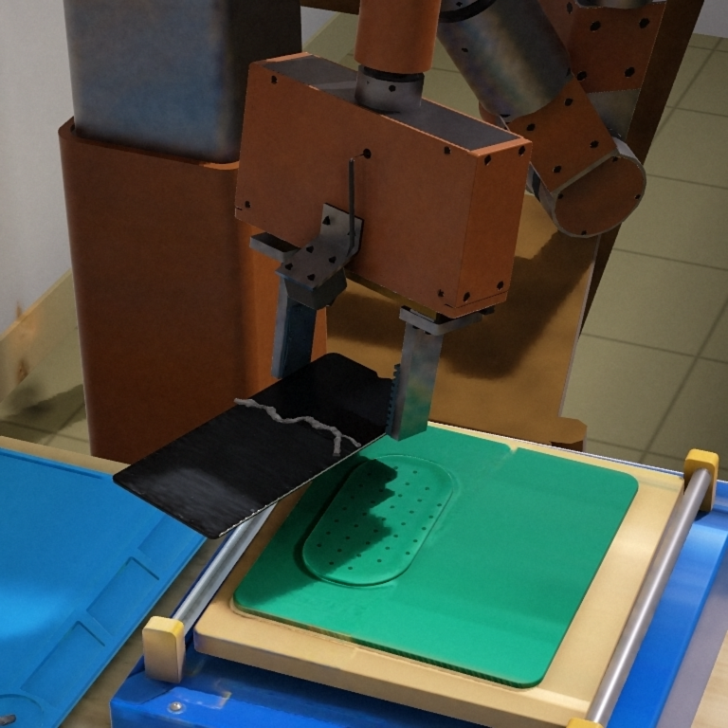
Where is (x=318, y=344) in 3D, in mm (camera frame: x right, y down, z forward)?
(-33, -14, 1625)

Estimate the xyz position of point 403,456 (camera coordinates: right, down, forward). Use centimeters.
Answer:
(2.2, 5.1, 121.9)

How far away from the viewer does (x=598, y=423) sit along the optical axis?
2775 millimetres

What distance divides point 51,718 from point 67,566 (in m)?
0.14

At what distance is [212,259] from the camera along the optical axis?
1.48 meters

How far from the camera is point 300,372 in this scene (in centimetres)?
122.1

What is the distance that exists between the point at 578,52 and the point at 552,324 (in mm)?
853

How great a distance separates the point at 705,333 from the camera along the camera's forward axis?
2.95 meters

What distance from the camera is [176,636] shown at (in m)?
1.09

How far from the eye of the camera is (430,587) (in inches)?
44.35

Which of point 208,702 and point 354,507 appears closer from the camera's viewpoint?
point 208,702

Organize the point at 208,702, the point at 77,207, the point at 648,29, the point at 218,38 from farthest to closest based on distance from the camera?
1. the point at 77,207
2. the point at 218,38
3. the point at 648,29
4. the point at 208,702

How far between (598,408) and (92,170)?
4.668ft

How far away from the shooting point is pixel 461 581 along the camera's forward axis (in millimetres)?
1130

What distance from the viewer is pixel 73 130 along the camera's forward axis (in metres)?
1.49

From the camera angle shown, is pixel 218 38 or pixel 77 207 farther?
pixel 77 207

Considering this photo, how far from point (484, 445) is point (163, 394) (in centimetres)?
38.7

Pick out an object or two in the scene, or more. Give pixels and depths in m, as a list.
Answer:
- black phone screen [271,438]: 1.166 m
